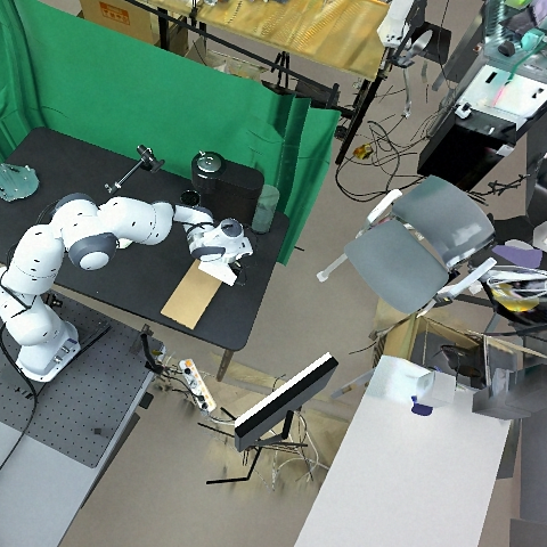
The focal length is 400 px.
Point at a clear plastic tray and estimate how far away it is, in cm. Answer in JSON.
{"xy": [16, 187], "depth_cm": 171.2}
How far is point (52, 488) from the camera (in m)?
1.27
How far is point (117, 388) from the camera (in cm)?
141.5
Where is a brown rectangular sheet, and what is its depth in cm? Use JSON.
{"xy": [185, 305], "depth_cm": 157.6}
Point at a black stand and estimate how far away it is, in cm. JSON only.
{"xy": [148, 157], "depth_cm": 162.2}
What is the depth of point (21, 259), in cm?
96.8
